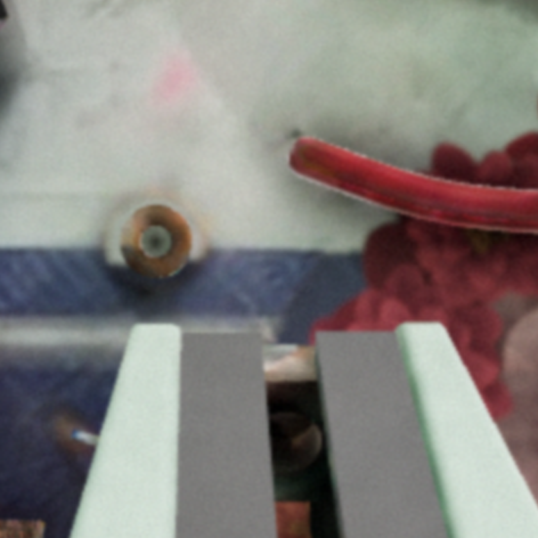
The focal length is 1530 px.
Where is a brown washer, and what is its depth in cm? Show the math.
Pixel: (151, 215)
Edge pixels: (120, 241), (193, 241)
Size in pixels = 193 - 120 = 73 px
Real size ≈ 1.5 cm
Depth = focal length · real size / size in pixels = 1530 · 1.5 / 73 = 31.4 cm
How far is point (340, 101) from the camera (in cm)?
30.8
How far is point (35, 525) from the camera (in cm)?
30.5
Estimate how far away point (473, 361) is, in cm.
29.9
